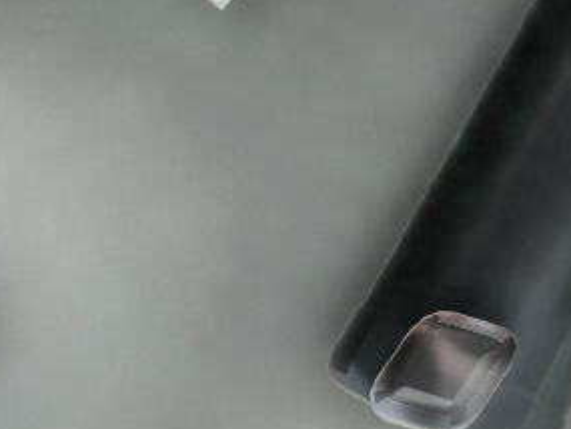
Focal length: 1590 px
1. Does the camera see the spot at (7, 13) from a shorter distance than the spot at (459, 321)?
No
2. How far from the camera would you say the spot at (119, 173) is?
12.0 inches
3. What depth would a depth sensor at the camera report for the spot at (509, 171)?
10.0 inches
4. is the spot at (249, 267) further away than 20 inches from cam
No
5. distance from camera to the spot at (369, 271)?
11.6 inches
